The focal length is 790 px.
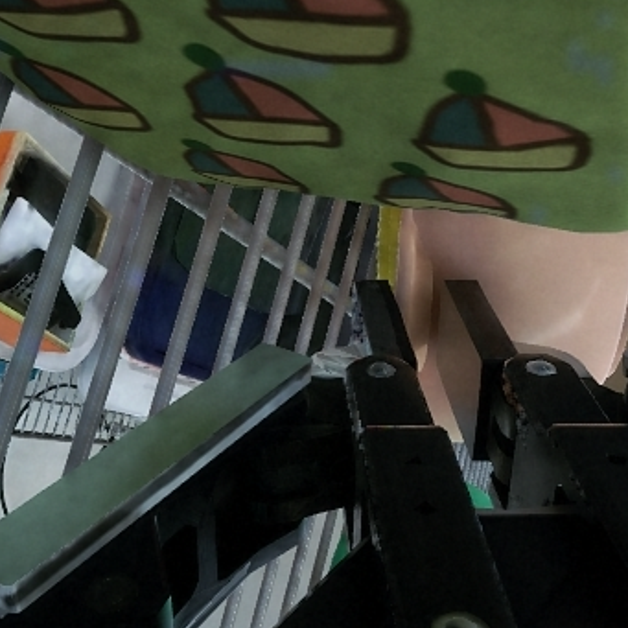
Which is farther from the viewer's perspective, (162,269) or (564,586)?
(162,269)

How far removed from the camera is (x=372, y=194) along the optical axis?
0.102 m

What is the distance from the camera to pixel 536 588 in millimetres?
90

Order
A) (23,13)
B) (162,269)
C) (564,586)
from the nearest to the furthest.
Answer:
(23,13) → (564,586) → (162,269)

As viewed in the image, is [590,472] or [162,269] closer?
[590,472]

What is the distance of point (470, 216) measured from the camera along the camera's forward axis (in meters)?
0.172

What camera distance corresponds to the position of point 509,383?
0.128 m

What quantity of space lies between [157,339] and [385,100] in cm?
71.8

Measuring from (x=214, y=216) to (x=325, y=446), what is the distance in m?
0.056

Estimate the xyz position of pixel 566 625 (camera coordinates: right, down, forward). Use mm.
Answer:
(27, 33, 86)

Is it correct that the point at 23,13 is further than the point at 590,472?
No

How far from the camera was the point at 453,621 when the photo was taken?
0.248 ft

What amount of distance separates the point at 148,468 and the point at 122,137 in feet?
0.142

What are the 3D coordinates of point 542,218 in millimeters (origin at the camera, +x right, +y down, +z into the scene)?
(28, -12, 96)

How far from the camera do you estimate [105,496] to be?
0.093 metres

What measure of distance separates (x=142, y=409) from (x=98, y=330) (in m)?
0.140

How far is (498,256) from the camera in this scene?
17.2 centimetres

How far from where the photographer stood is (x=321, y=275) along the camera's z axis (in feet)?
0.692

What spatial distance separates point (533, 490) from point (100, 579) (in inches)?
2.46

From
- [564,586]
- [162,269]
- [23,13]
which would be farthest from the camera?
[162,269]

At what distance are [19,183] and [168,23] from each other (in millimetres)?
580

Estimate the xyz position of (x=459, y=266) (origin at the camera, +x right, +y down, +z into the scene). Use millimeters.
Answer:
(32, -11, 174)

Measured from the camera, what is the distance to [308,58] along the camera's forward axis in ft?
0.212
